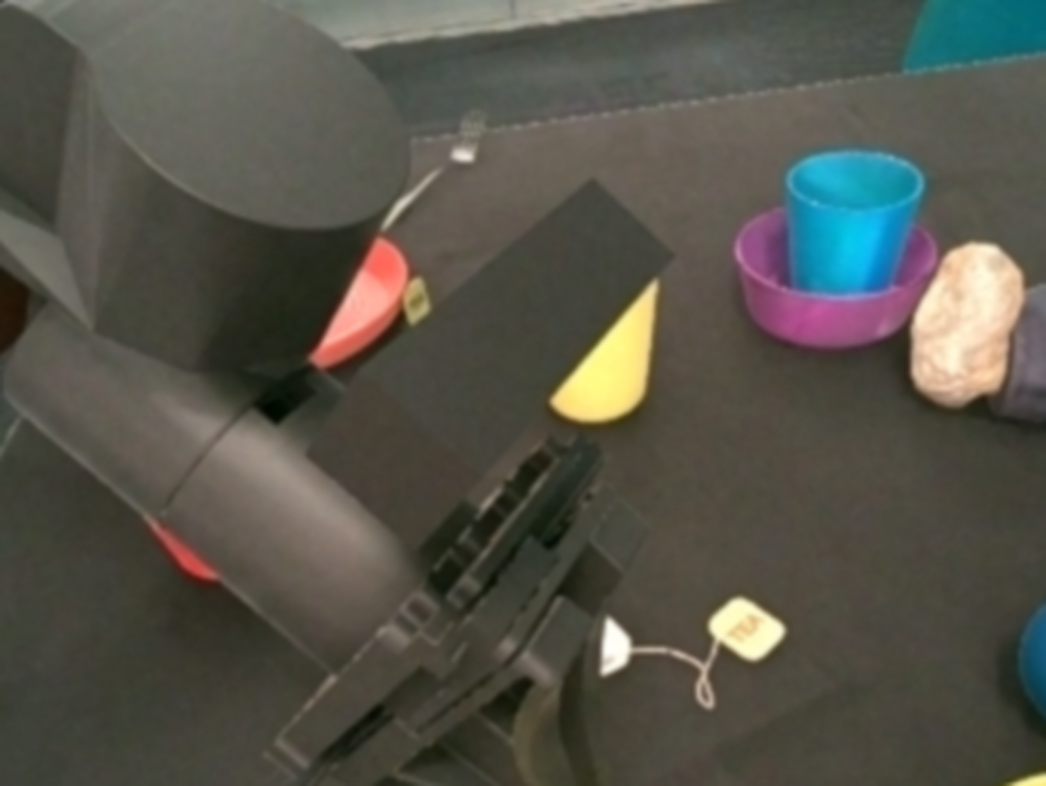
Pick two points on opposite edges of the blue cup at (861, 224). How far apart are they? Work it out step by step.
Actual size ≈ 6.8 cm
Opposite edges: (789, 224), (910, 224)
Apparent size = 910 - 789 = 121 px
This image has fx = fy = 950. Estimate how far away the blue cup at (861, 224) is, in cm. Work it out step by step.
Distance from the camera = focal length · actual size / apparent size = 950 · 6.8 / 121 = 53.4 cm
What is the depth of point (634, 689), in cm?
41.7
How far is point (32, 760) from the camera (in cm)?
41.9
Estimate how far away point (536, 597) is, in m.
0.201
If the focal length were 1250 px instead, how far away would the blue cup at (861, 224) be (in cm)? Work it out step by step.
Distance from the camera = focal length · actual size / apparent size = 1250 · 6.8 / 121 = 70.2 cm
